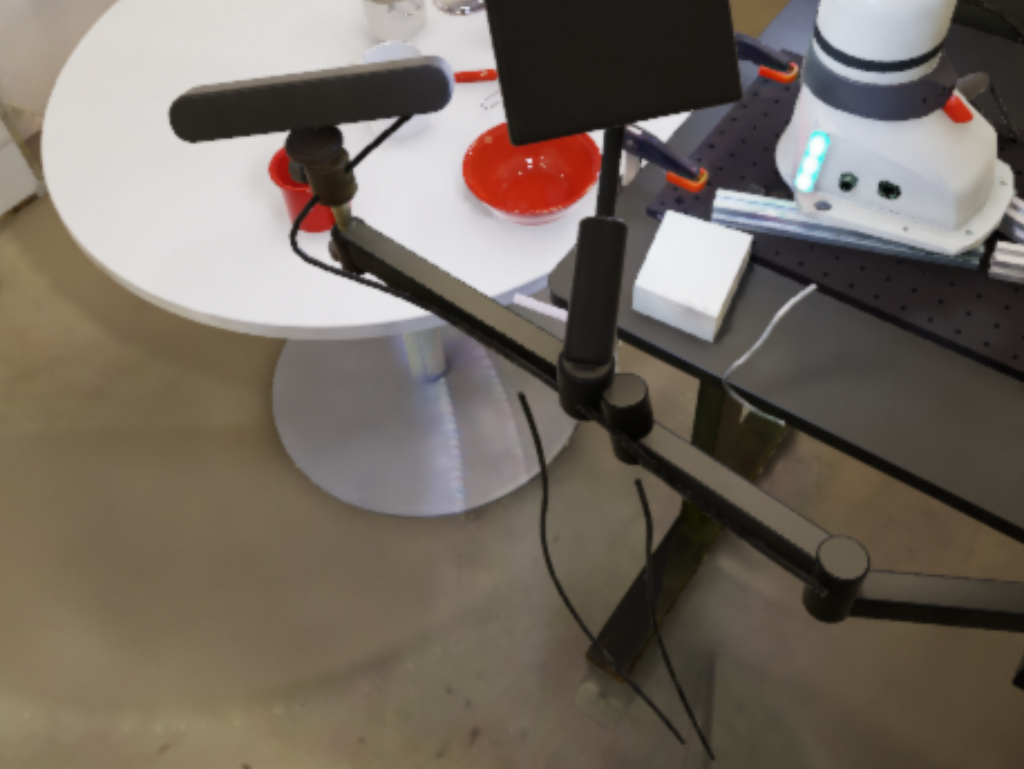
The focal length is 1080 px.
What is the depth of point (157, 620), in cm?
179.7
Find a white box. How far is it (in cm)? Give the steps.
Pixel: (694, 262)
Opposite edges: (648, 253), (735, 290)
Apparent span = sqrt((735 - 648)^2 + (290 - 253)^2) = 95 px
Physical span: about 8.8 cm
Depth = focal length * physical span / apparent span = 1080 * 8.8 / 95 = 100.0 cm
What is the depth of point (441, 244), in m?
1.273
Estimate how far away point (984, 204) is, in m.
1.020
